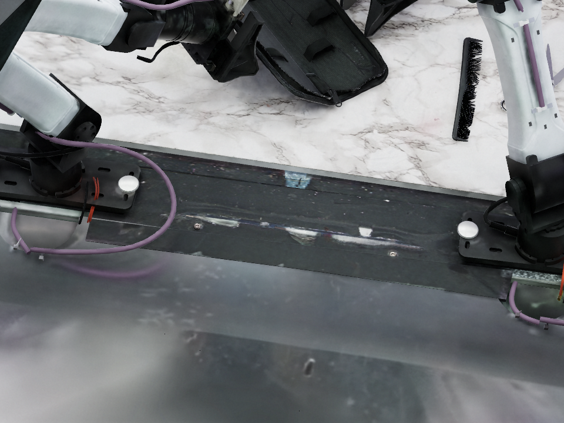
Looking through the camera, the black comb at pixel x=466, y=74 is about 2.3 metres away.
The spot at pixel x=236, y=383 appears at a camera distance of 2.1 metres.
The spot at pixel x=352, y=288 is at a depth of 2.1 metres.
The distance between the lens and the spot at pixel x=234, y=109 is 2.3 metres.
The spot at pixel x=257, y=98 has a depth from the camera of 2.3 metres.
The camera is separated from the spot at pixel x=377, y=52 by 2.3 metres.
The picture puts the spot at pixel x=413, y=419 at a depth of 2.0 metres.
